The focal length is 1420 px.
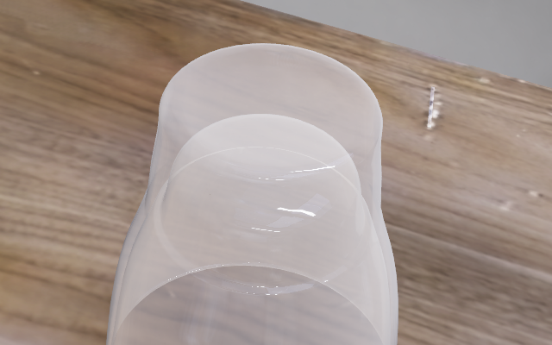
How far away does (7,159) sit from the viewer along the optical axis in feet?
1.71

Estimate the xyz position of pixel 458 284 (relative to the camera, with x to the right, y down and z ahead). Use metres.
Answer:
(0.063, 0.038, 0.488)

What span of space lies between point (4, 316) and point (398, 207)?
0.15 metres

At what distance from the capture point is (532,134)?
55.3 cm

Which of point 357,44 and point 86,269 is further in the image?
point 357,44

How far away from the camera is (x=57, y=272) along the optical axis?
47.9cm

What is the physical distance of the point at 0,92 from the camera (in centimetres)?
55.1

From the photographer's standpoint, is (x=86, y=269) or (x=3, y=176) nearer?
(x=86, y=269)

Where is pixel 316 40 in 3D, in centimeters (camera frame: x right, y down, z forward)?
(1.7, -5.5, 59.1)

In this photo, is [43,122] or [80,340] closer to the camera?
[80,340]

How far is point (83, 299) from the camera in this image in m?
0.47

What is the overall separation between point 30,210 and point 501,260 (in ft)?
0.55

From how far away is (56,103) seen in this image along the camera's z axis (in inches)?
21.57

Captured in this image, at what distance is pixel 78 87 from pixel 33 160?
4.7 cm

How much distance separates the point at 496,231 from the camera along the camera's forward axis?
0.51m

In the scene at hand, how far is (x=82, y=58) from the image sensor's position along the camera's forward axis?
57.1cm

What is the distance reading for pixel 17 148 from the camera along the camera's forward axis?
526 mm

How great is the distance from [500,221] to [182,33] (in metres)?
0.16

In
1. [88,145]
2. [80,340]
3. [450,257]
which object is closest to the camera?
[80,340]

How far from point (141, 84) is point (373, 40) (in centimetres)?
10.3

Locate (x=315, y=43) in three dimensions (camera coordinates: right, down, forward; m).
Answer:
(0.016, -0.054, 0.590)

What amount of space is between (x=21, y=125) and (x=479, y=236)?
0.580 ft

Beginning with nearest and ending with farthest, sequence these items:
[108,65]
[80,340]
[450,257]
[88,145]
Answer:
1. [80,340]
2. [450,257]
3. [88,145]
4. [108,65]
